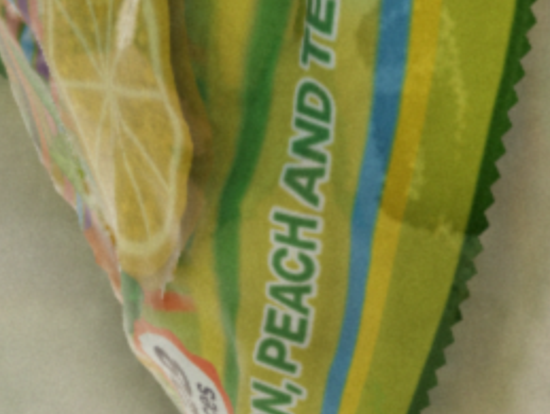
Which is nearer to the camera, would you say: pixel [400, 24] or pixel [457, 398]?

Pixel [400, 24].

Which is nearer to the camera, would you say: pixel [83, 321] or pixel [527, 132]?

Pixel [527, 132].

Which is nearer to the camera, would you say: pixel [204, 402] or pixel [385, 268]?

Pixel [385, 268].

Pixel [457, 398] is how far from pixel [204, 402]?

1.1 in.

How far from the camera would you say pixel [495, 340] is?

5.8 in.

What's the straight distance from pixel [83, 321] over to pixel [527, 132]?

3.6 in.

